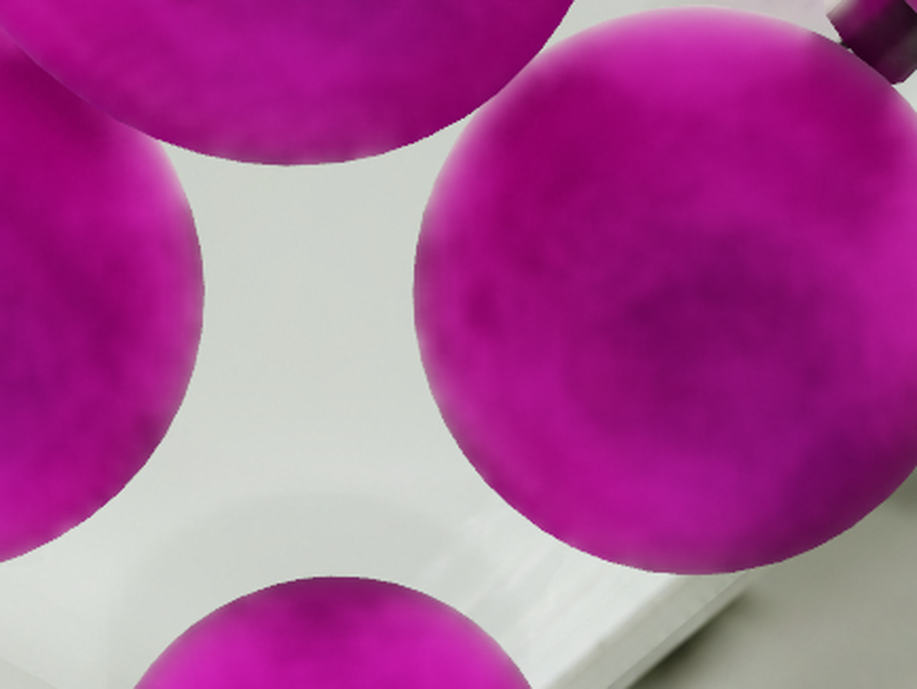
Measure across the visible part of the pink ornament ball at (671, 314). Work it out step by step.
True size ≈ 5.1 cm
Endpoints: (494, 492), (895, 91)
Size in pixels = √((895 − 494)² + (492 − 91)²) = 567 px
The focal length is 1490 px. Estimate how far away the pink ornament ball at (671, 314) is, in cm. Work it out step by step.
Distance from the camera = focal length × true size / size in pixels = 1490 × 5.1 / 567 = 13.4 cm
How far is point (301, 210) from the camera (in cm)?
16.9
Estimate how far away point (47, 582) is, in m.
0.193
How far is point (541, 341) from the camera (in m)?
0.126
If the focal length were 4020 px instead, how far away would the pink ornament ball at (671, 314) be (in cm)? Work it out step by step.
Distance from the camera = focal length × true size / size in pixels = 4020 × 5.1 / 567 = 36.2 cm
